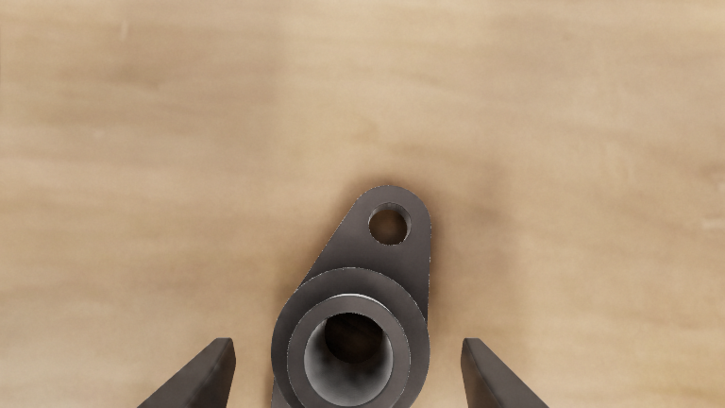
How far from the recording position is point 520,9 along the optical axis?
168mm

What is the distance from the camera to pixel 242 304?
144mm

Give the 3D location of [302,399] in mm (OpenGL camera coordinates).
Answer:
(-14, -45, -91)

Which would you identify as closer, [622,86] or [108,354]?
[108,354]

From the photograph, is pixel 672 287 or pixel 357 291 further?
pixel 672 287

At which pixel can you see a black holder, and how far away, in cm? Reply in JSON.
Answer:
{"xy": [404, 367], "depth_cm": 9.2}

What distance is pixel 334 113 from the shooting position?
15.9cm

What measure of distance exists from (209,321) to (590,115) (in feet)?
0.555

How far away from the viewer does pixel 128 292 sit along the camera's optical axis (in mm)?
145

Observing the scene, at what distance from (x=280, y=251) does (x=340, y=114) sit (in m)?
0.060

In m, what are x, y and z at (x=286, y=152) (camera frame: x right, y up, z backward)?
(-0.030, 0.021, -0.156)

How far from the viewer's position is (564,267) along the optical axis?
0.147 meters

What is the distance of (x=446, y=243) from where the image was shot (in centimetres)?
14.8

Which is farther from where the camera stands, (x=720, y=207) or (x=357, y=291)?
(x=720, y=207)

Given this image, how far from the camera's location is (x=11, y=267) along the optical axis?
5.79 inches

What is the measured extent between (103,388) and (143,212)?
0.064 m

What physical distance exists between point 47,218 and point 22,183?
1.9cm

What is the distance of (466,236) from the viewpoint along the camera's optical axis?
0.149 meters
